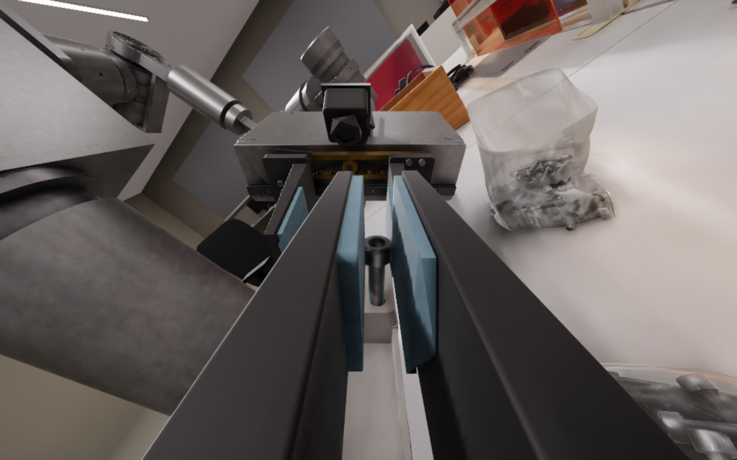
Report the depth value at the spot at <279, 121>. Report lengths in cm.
18.6 cm.
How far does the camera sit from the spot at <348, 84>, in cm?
12.4 cm.
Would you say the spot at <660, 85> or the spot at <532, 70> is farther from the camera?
The spot at <532, 70>.
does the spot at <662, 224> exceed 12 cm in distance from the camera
Yep.
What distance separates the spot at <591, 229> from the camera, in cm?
18.8 cm.
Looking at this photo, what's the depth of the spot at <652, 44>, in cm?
29.5 cm.
